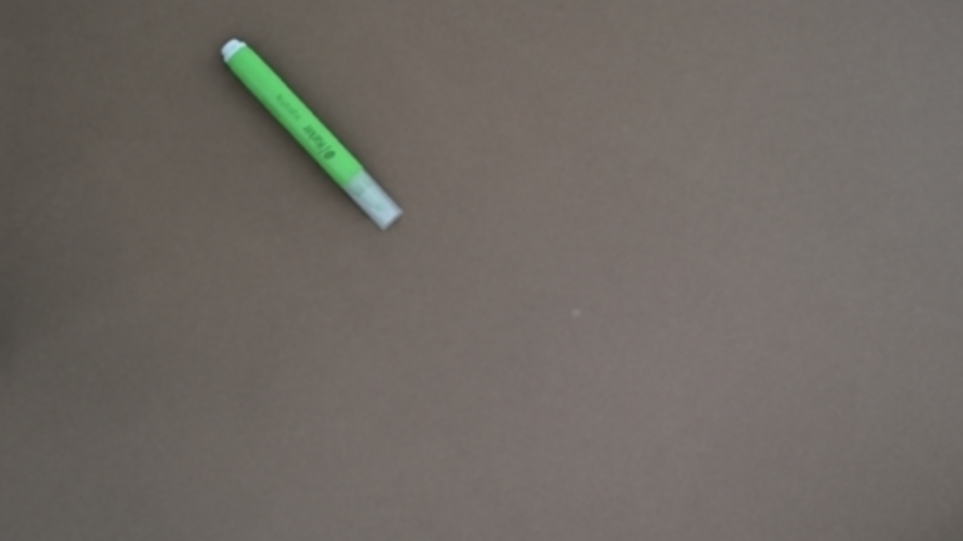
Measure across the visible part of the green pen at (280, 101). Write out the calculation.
True size ≈ 10.1 cm
Endpoints: (226, 43), (351, 177)
Size in the image = sqrt((351 - 226)^2 + (177 - 43)^2) = 183 px
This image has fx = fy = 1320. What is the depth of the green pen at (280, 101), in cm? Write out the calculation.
Distance from the camera = focal length * true size / size in the image = 1320 * 10.1 / 183 = 72.9 cm
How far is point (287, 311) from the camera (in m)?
0.74
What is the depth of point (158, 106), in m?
0.74
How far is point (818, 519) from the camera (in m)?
0.80
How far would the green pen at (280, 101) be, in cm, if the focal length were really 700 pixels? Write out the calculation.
Distance from the camera = focal length * true size / size in the image = 700 * 10.1 / 183 = 38.6 cm
